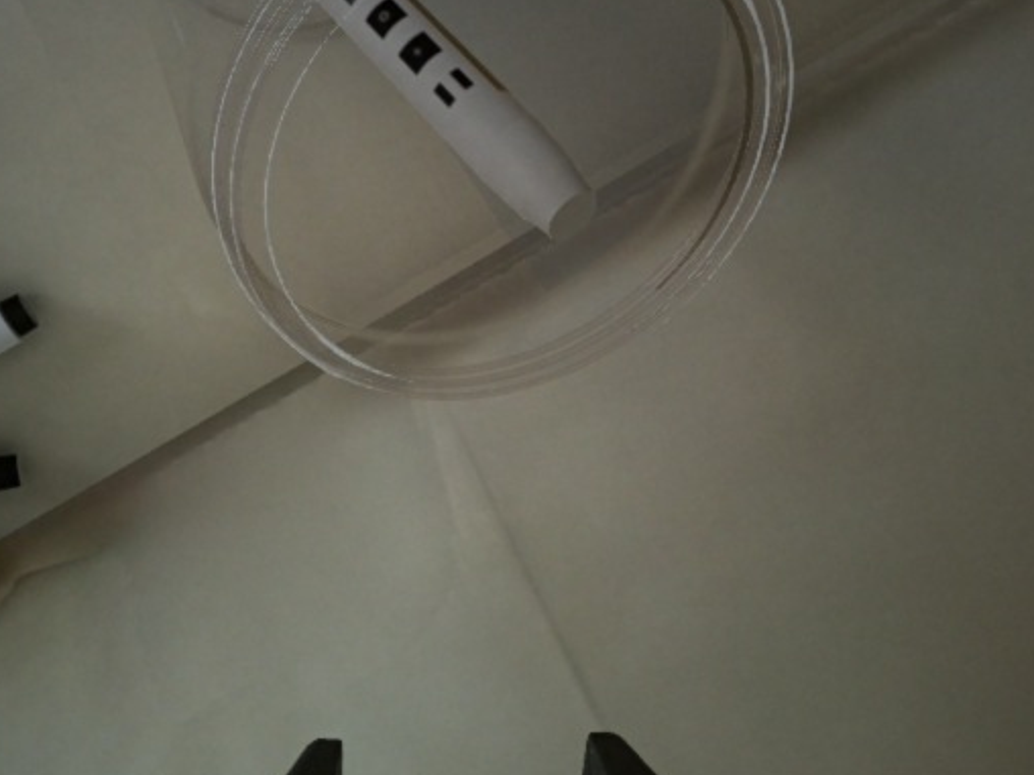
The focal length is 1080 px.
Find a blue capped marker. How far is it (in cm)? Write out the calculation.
Position in the image: (511, 149)
Opposite edges: (443, 137), (499, 81)
Size in the image = sqrt((499 - 443)^2 + (137 - 81)^2) = 79 px
True size ≈ 1.7 cm
Depth = focal length * true size / size in the image = 1080 * 1.7 / 79 = 23.2 cm
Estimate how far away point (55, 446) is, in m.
0.399
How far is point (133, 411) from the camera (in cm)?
40.0
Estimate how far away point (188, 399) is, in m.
0.405
